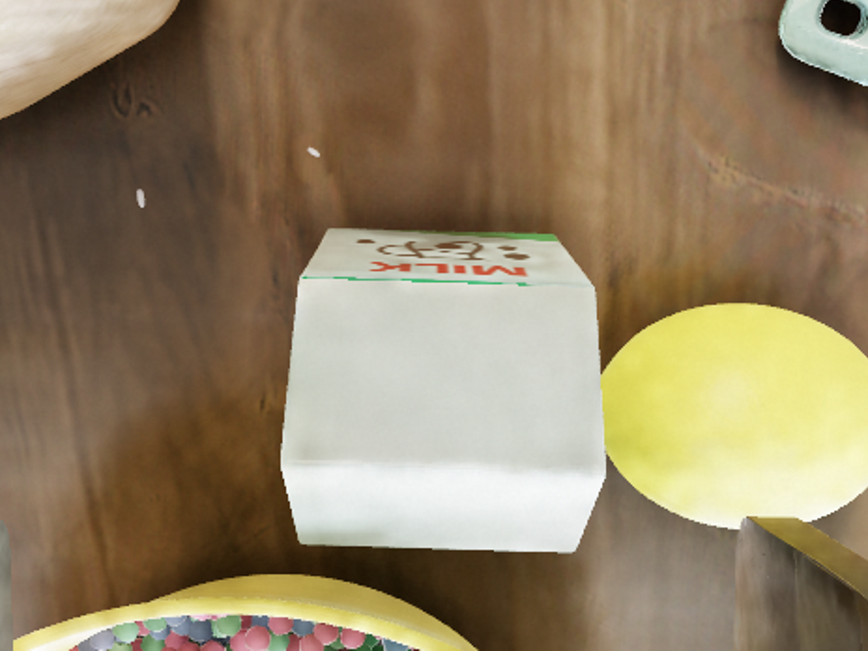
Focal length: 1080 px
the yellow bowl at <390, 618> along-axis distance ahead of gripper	81mm
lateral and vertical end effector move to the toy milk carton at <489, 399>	right 15mm; up 15mm
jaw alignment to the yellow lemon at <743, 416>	right 63mm; up 8mm
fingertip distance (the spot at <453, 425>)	53mm
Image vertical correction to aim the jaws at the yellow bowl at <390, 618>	down
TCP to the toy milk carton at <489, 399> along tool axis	54mm
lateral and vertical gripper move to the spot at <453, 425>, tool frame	right 9mm; up 11mm
